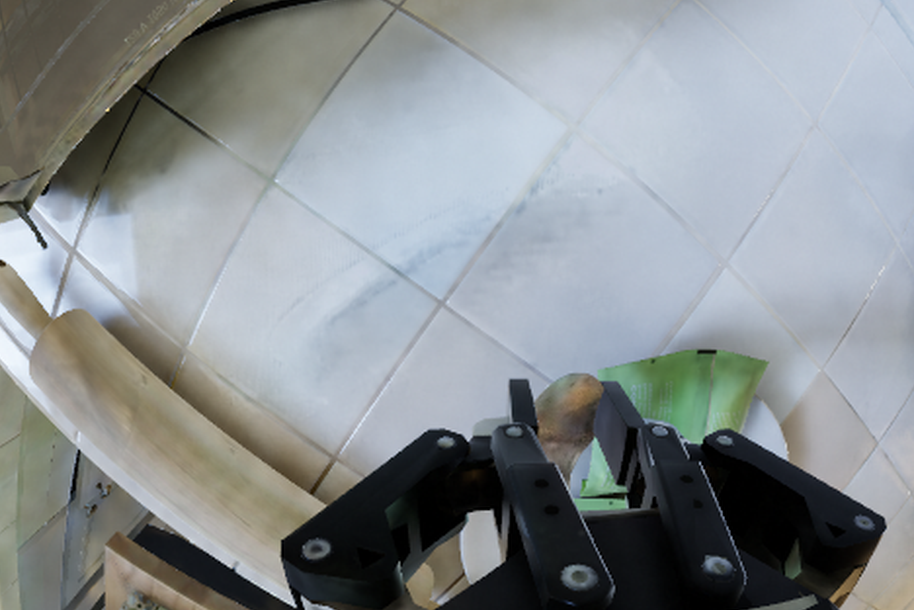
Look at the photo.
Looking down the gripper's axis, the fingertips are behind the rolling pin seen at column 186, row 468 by 1.5 cm.
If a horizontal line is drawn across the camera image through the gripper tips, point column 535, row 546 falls below it.
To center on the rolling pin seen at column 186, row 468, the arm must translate left.
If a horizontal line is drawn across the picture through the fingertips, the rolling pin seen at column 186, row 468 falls below it.
